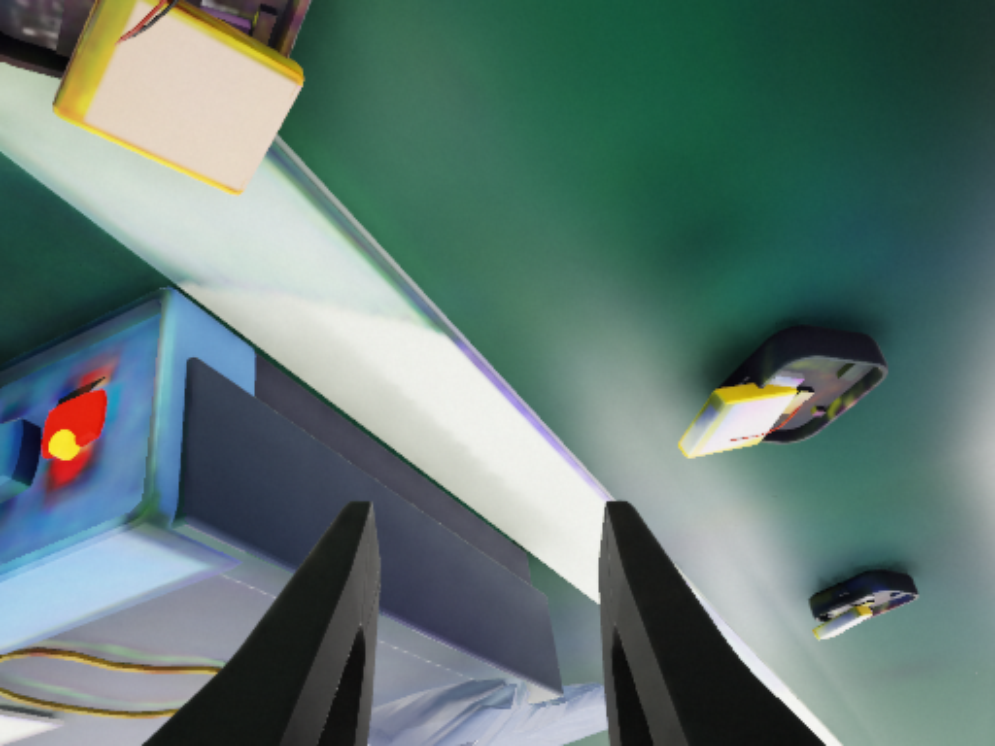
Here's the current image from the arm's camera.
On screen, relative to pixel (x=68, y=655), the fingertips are higher.
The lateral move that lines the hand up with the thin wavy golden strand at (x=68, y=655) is 11.2 cm to the left.
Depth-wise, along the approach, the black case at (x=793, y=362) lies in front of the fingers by 12.9 cm.
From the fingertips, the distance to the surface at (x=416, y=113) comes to 10.4 cm.
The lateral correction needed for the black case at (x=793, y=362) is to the right.
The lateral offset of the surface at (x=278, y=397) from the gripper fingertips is 5.8 cm to the left.
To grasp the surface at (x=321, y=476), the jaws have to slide left.
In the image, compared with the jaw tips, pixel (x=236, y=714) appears lower.
